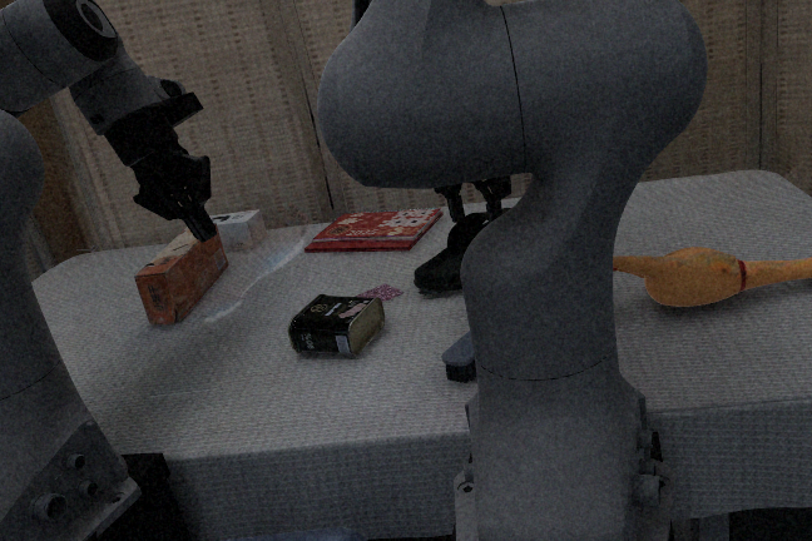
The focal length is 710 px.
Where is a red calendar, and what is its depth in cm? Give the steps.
Pixel: (401, 229)
Endpoints: (317, 234), (429, 228)
Apparent size = sqrt((429 - 317)**2 + (234 - 228)**2) = 112 px
Real size ~ 22.0 cm
Depth = focal length * real size / apparent size = 710 * 22.0 / 112 = 139.5 cm
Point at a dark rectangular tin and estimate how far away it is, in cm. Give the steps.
Pixel: (347, 324)
Endpoints: (289, 322), (383, 326)
Apparent size = sqrt((383 - 289)**2 + (326 - 322)**2) = 94 px
Real size ~ 12.6 cm
Depth = focal length * real size / apparent size = 710 * 12.6 / 94 = 95.2 cm
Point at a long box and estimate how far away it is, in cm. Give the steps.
Pixel: (166, 281)
Endpoints: (161, 251), (204, 294)
Apparent size = sqrt((204 - 161)**2 + (294 - 251)**2) = 61 px
Real size ~ 9.7 cm
Depth = focal length * real size / apparent size = 710 * 9.7 / 61 = 112.9 cm
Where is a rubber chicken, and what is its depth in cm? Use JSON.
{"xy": [702, 283], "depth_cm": 86.2}
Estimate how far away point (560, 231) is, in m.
0.462
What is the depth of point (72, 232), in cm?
180.1
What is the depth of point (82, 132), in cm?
148.4
